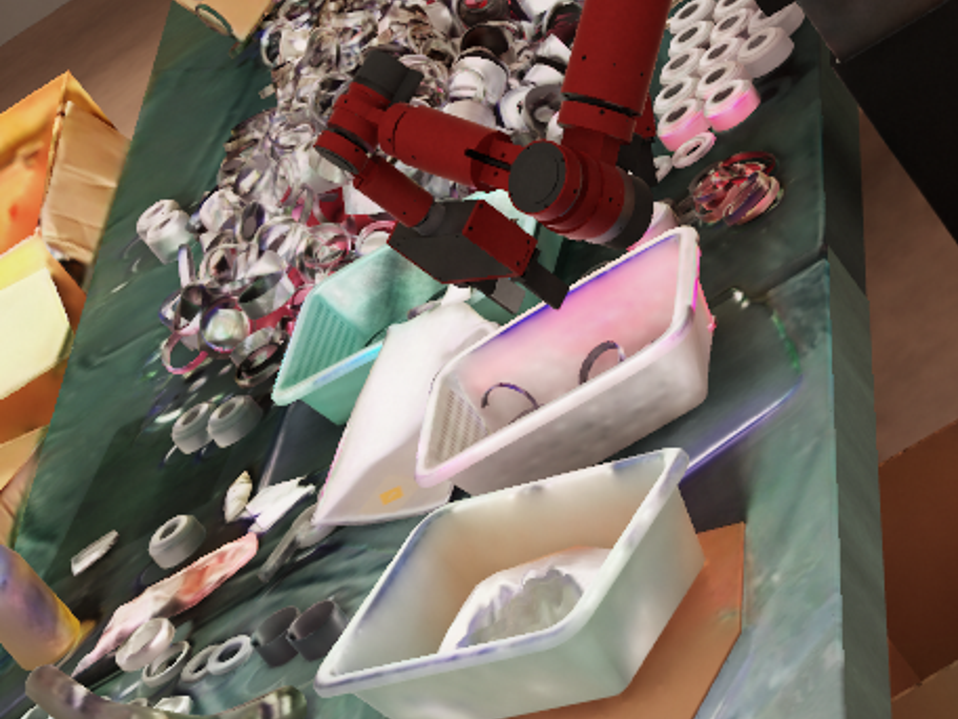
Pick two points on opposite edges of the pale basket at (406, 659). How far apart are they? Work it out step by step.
Real span: about 39.6 cm
Edges: (332, 649), (703, 556)
Span in pixels = sqrt((703 - 332)^2 + (649 - 556)^2) = 382 px
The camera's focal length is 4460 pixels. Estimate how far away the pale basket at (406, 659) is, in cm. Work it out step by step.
Depth = focal length * real span / span in pixels = 4460 * 39.6 / 382 = 462.3 cm
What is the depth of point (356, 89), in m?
4.58
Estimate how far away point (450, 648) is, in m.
4.43
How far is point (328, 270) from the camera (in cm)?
547.1
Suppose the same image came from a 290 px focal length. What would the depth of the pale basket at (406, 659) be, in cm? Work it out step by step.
Depth = focal length * real span / span in pixels = 290 * 39.6 / 382 = 30.1 cm
